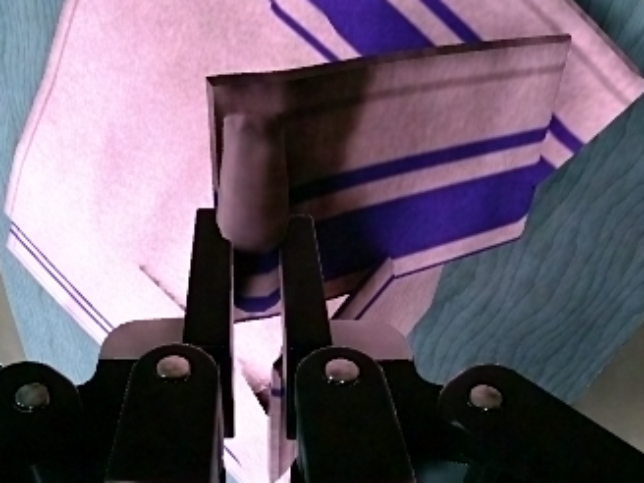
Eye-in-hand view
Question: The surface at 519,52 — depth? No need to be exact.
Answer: 13 centimetres

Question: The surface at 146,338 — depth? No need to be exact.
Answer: 9 centimetres

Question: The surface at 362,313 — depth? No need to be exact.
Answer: 15 centimetres

